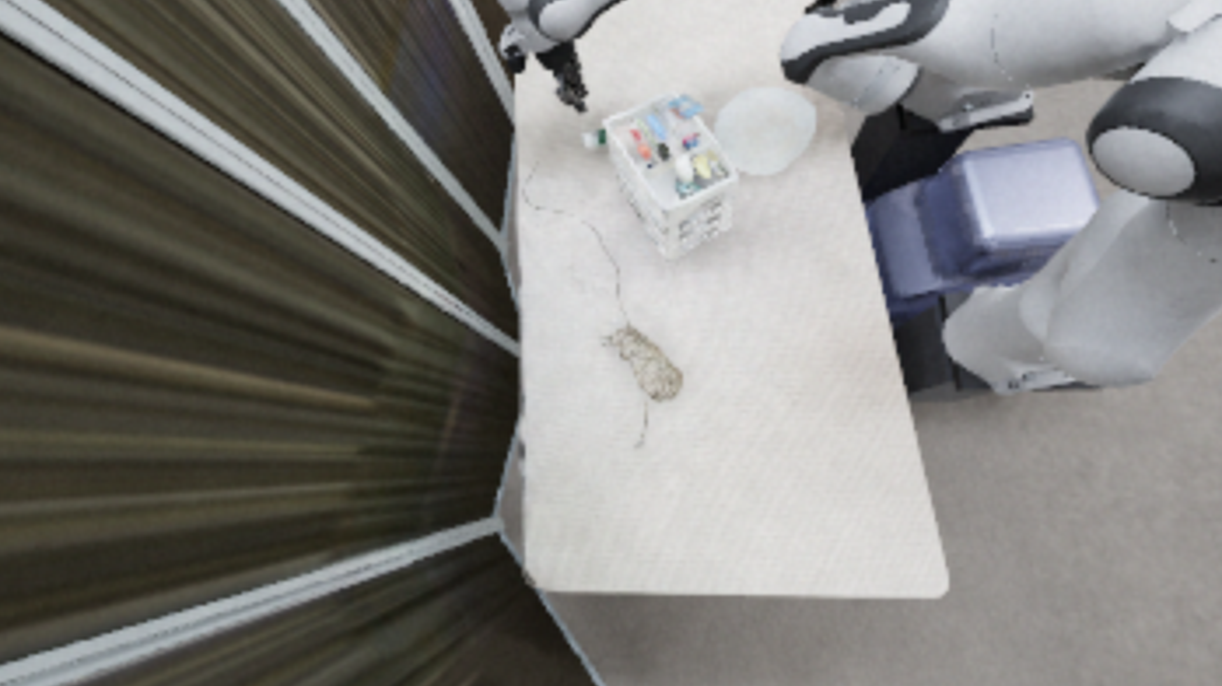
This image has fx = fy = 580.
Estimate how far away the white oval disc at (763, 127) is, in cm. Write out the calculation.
Real size ≈ 18.6 cm
Edges: (733, 98), (794, 158)
Apparent size = √((794 - 733)² + (158 - 98)²) = 86 px
Depth = focal length × real size / apparent size = 580 × 18.6 / 86 = 125.4 cm
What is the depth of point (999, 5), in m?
0.55
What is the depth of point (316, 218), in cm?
77.7
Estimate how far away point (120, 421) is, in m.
0.57
